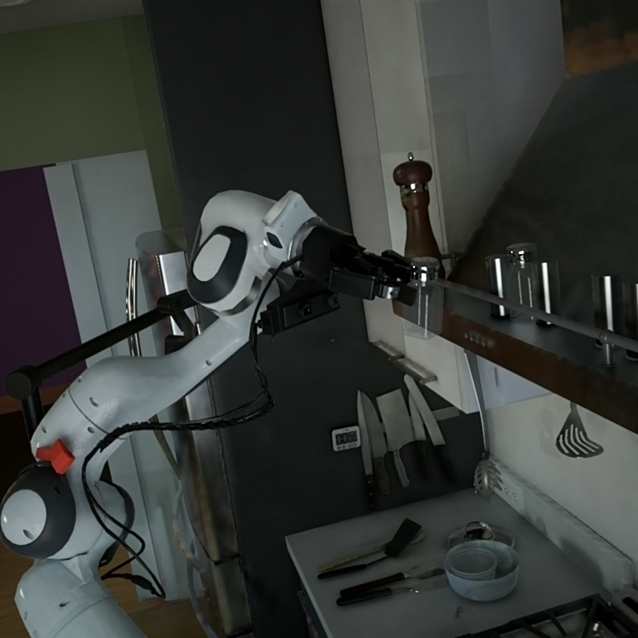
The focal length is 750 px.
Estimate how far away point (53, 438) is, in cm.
102.0
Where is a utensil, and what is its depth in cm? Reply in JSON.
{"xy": [469, 356], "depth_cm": 142.3}
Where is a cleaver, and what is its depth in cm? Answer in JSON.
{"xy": [390, 418], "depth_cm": 215.2}
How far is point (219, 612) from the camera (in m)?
2.212
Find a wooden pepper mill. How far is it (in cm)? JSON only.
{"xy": [417, 228], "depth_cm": 128.8}
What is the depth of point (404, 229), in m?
1.647
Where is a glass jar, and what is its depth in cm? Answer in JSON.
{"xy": [425, 314], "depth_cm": 90.7}
